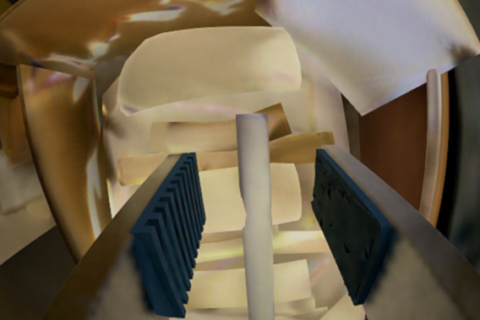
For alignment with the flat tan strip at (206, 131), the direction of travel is left.
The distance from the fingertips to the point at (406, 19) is 9.2 cm.
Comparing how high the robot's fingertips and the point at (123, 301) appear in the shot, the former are higher.
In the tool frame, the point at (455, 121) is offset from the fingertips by 11.2 cm right, 2.1 cm up and 2.9 cm forward.
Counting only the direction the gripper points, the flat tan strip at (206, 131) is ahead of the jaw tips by 5.3 cm.
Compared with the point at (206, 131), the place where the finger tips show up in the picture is lower.
